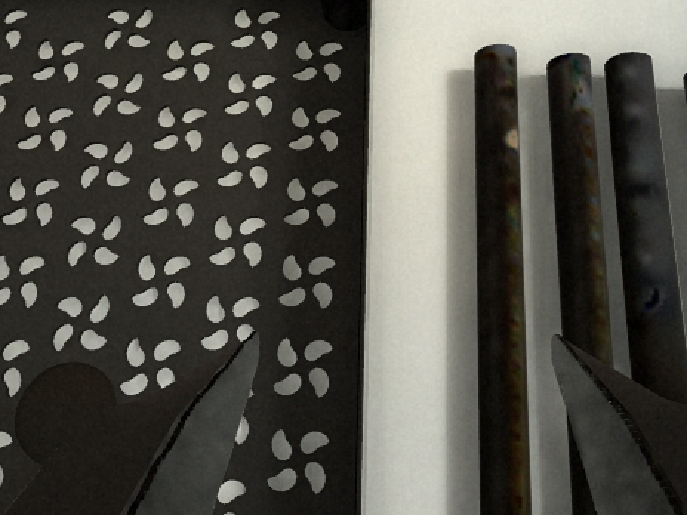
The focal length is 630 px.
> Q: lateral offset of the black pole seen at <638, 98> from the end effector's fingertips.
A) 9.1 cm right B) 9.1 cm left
A) 9.1 cm right
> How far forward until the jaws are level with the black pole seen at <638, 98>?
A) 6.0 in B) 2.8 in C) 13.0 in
A) 6.0 in
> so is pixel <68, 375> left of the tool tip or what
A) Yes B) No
A) Yes
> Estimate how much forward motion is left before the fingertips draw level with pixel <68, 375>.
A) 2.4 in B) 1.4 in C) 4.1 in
C) 4.1 in
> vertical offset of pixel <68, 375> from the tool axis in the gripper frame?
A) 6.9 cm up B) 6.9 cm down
B) 6.9 cm down
